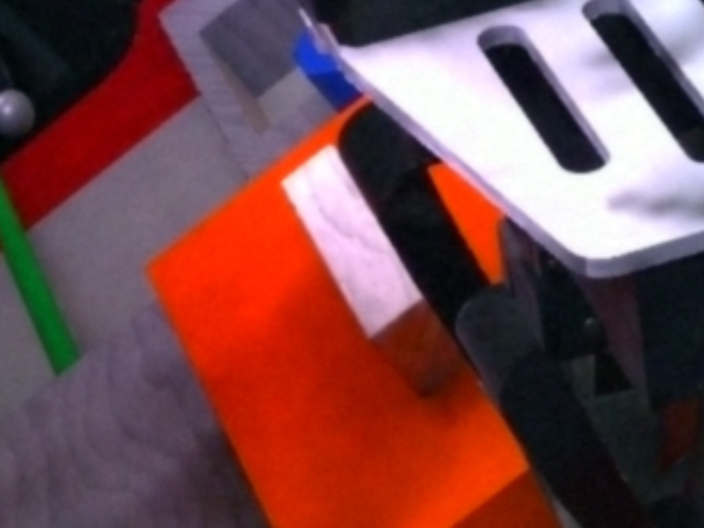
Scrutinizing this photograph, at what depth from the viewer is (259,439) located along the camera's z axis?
2.207 ft

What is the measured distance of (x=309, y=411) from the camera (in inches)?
26.37

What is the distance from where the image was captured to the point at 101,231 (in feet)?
2.777

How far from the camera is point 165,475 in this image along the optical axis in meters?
0.714

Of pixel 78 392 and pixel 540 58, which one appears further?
pixel 78 392

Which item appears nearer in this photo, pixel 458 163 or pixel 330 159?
pixel 458 163

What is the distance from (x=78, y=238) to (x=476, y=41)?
1.107 ft

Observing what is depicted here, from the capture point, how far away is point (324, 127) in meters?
0.725

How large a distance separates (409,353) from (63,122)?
0.201 m

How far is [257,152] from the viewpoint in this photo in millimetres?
766

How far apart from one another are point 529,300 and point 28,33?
0.267ft

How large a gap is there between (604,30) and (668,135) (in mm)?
65

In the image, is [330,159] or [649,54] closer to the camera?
[649,54]

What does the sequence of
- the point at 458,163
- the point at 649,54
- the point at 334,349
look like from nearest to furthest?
the point at 458,163 → the point at 649,54 → the point at 334,349

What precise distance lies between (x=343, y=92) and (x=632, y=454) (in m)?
0.155

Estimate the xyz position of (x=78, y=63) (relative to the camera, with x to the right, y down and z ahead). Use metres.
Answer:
(-0.035, -0.026, 0.499)

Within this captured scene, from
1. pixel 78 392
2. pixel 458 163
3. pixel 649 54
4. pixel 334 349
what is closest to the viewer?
pixel 458 163

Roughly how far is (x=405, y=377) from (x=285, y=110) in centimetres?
18.4

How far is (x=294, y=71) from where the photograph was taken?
822 mm

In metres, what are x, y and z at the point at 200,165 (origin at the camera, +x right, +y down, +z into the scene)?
(-0.033, -0.021, 0.845)

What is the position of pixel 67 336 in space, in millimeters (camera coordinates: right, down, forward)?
(-57, 14, 772)

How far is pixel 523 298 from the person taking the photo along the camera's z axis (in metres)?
0.535

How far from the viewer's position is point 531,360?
0.529 metres
